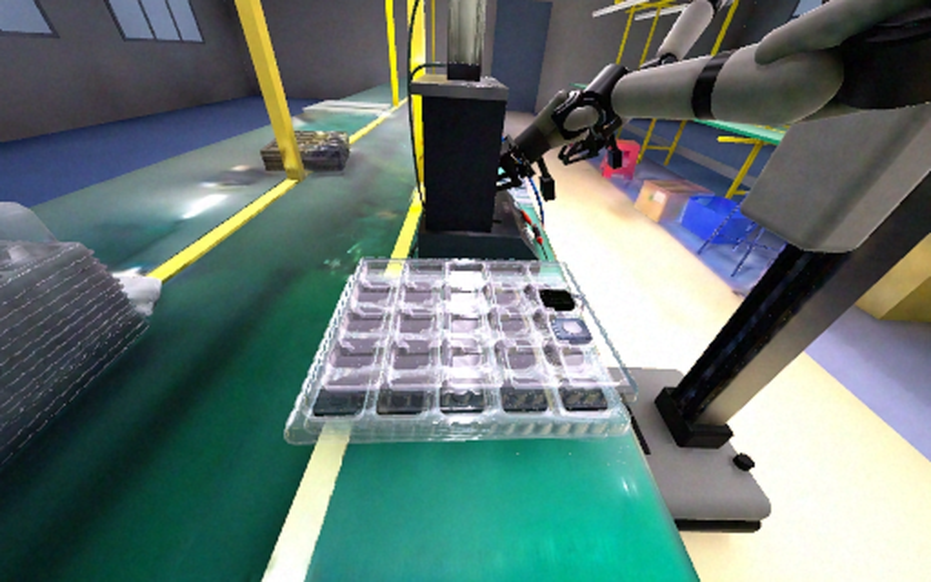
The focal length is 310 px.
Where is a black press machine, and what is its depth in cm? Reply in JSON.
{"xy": [490, 226], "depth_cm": 55.4}
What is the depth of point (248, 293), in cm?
54.2
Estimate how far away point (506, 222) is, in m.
0.60
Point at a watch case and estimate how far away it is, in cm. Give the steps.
Location: (575, 337)
Opposite edges: (555, 331), (590, 331)
Span in pixels = 590 - 555 = 35 px
Real span ≈ 4.4 cm
Distance from the camera = focal length * real span / span in pixels = 310 * 4.4 / 35 = 39.0 cm
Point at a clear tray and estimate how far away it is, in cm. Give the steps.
Location: (388, 310)
Opposite edges: (329, 334), (607, 332)
Span in pixels = sqrt((607 - 329)^2 + (334 - 332)^2) = 278 px
Real span ≈ 31.8 cm
Distance from the camera = focal length * real span / span in pixels = 310 * 31.8 / 278 = 35.5 cm
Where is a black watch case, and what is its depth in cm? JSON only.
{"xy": [560, 297], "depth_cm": 41.5}
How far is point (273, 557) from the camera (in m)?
0.26
